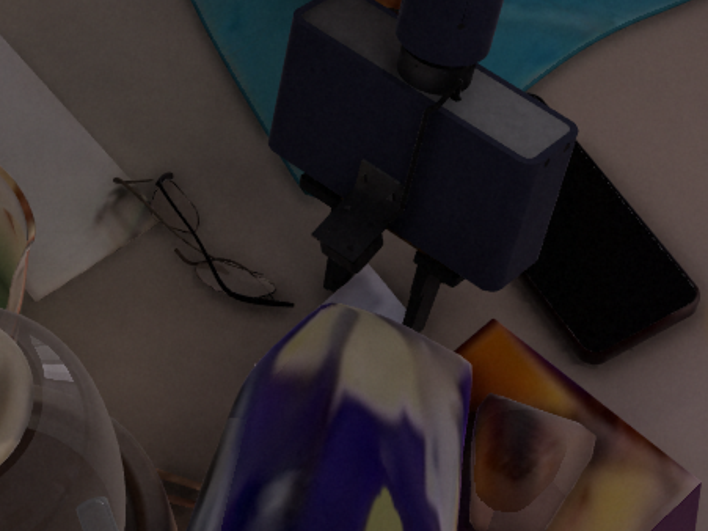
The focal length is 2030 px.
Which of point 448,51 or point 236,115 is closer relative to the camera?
point 448,51

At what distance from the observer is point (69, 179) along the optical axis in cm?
114.9

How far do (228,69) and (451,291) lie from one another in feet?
0.655

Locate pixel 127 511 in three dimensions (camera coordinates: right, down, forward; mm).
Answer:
(-104, 113, 940)

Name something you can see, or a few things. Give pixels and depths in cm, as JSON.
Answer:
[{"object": "black rimmed glasses", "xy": [179, 214], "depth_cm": 111.2}]

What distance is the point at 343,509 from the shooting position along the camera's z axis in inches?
33.12

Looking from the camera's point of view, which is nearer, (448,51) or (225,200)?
(448,51)

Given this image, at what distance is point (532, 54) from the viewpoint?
119.5cm

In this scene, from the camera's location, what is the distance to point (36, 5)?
1.225 meters

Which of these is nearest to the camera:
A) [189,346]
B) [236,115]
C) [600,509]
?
[600,509]

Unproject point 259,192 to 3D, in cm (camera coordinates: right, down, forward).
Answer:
(-5.3, -4.1, 114.6)

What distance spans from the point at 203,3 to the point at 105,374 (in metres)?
0.259

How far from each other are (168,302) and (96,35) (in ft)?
0.645

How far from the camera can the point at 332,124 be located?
3.299ft

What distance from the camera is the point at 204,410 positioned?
1.068 metres

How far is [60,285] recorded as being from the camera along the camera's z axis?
111.0 cm

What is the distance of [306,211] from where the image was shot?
113.9 cm

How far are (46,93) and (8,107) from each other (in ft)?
0.076
